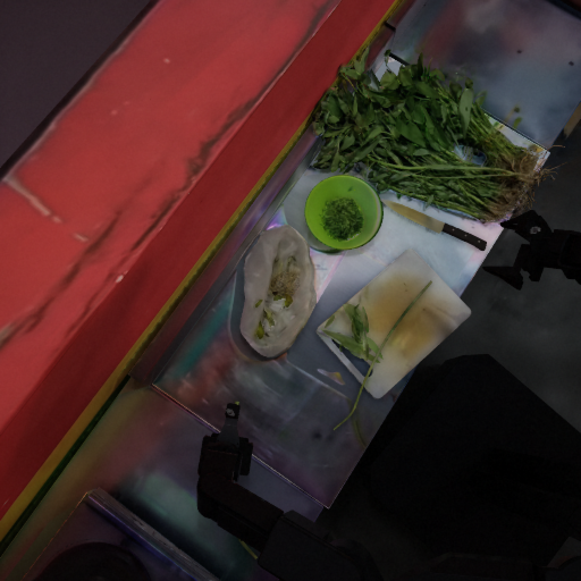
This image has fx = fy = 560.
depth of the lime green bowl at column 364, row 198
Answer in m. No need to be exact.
1.3
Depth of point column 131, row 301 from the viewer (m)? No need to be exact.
1.0
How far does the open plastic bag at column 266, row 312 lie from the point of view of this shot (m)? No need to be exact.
1.3
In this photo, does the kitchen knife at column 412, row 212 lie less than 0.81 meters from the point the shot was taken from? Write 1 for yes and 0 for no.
0
